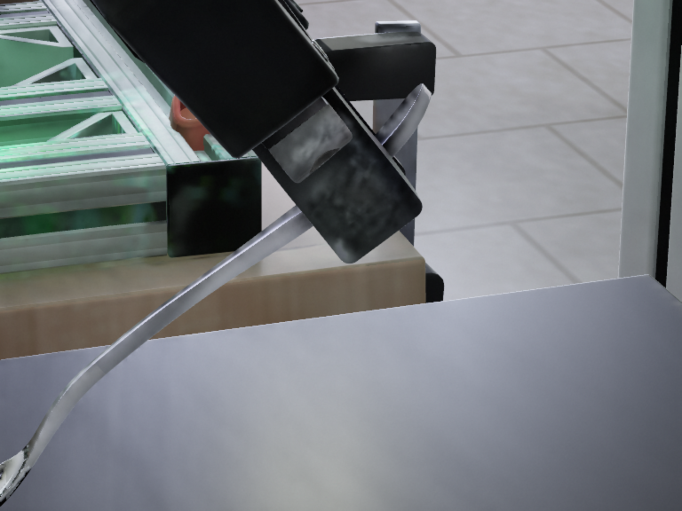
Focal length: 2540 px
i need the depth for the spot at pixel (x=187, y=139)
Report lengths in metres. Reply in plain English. The distance between the lens and the spot at pixel (x=187, y=139) is 1.064 m.
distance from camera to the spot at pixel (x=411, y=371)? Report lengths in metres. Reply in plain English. Measured from the camera, the spot at pixel (x=411, y=371) is 0.918 m away.
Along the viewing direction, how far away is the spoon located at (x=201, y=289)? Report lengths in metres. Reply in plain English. In camera coordinates, the spoon located at (x=201, y=289) has a depth of 0.555 m.
